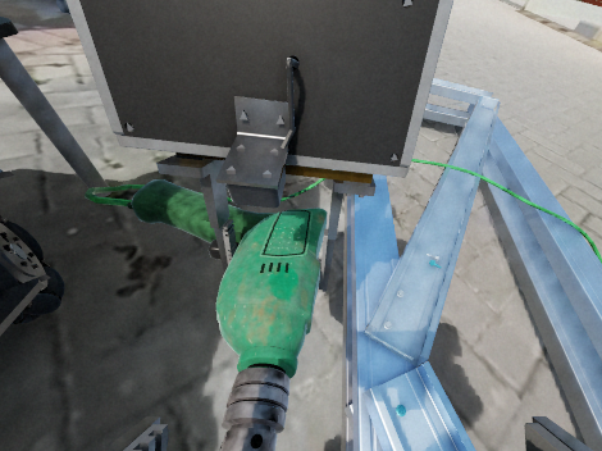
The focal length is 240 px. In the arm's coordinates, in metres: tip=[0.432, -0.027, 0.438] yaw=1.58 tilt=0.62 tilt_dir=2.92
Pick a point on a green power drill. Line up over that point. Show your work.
Green power drill: at (272, 320)
Going straight down, the gripper lands at: (297, 439)
Offset right in the image ≈ -0.031 m
Offset up in the image ≈ 0.054 m
Image right, in the arm's axes = (cos(yaw), sin(yaw)) = (cos(1.58), sin(1.58)) = (-0.009, 1.000)
Image up, in the arm's axes = (-sin(yaw), cos(yaw)) = (-1.000, -0.009)
Move = offset right × image right + offset up × image up = -0.031 × (-0.009, 1.000) + 0.054 × (-1.000, -0.009) = (-0.054, -0.031) m
New position = tip + move = (0.432, -0.027) + (-0.054, -0.031) = (0.378, -0.058) m
Distance to move = √((-0.054)² + (-0.031)²) = 0.062 m
Lined up before moving (within 0.02 m)? 0.062 ≥ 0.02, so no
